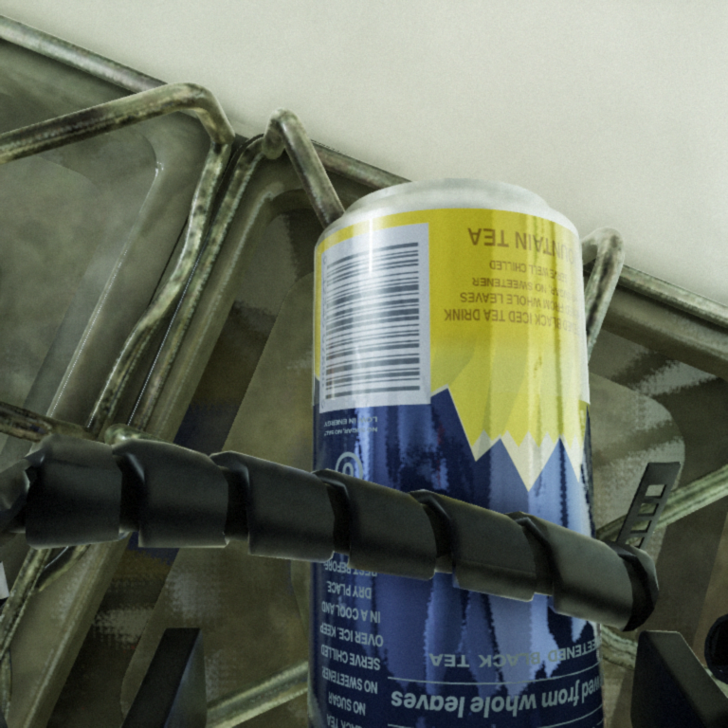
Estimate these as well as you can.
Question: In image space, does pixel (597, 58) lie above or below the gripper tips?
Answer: above

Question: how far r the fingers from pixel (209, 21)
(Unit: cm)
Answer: 19.6

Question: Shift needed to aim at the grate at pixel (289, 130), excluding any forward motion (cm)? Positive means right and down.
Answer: -3.1, -10.5

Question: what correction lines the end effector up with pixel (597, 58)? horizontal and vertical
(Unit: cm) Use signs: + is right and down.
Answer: 7.0, -13.4

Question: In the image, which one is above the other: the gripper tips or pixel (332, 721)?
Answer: the gripper tips

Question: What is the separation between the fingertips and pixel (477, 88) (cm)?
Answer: 17.5

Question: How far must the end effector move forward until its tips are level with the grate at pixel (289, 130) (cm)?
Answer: 6.7

